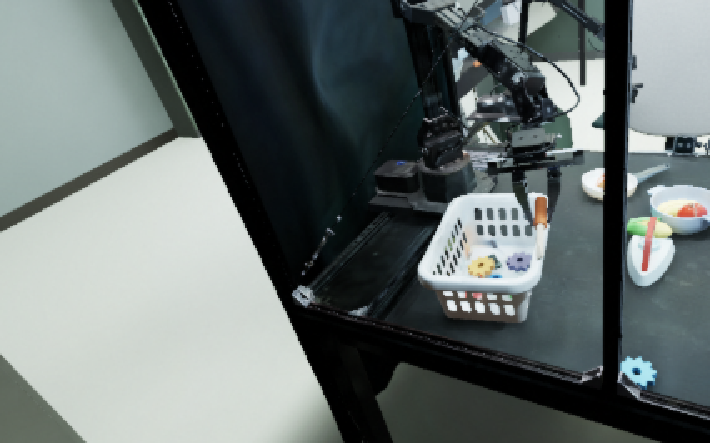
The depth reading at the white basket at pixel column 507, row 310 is 83.6cm.
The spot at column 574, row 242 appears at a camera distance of 94.6cm.
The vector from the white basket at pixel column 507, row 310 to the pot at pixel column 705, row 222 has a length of 40.2cm.
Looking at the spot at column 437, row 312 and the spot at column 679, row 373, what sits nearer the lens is the spot at column 679, row 373.
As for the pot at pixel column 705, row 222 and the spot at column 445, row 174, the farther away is the spot at column 445, row 174.
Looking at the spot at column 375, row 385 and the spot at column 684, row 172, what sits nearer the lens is the spot at column 684, row 172.
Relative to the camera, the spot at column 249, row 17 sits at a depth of 85.9cm.
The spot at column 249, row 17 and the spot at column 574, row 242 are 71.9cm apart.
